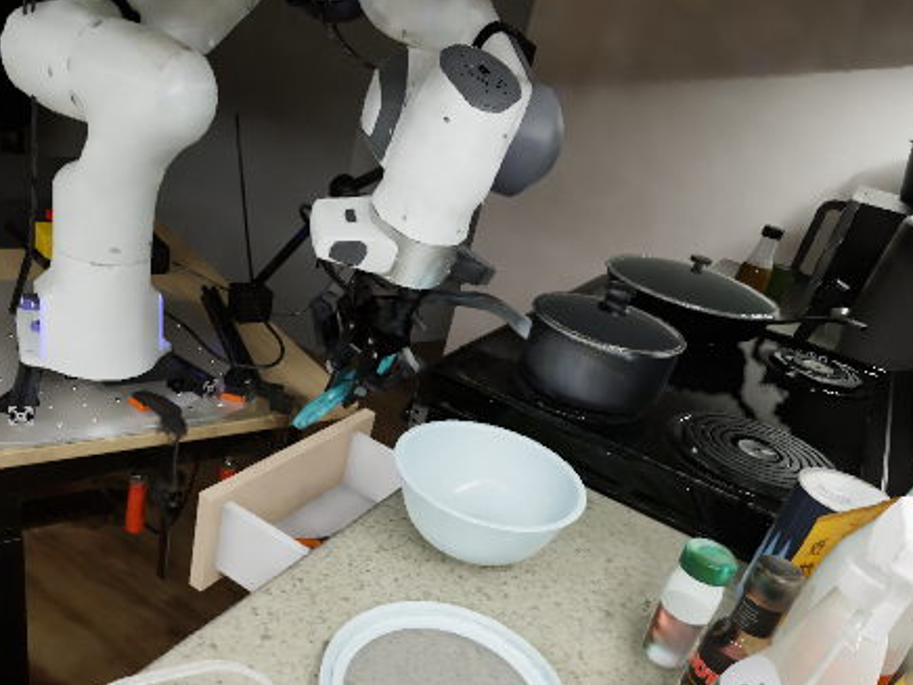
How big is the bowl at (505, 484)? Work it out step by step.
Actual size ≈ 17.2 cm
Edges: (404, 493), (585, 493)
Size in the image = 585 - 404 = 181 px
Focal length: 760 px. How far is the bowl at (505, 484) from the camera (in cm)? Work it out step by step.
Distance from the camera = focal length × actual size / size in the image = 760 × 17.2 / 181 = 72.2 cm
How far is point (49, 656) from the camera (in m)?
1.602
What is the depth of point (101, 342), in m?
0.910
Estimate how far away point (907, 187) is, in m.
1.712
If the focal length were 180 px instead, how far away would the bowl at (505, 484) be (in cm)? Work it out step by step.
Distance from the camera = focal length × actual size / size in the image = 180 × 17.2 / 181 = 17.1 cm
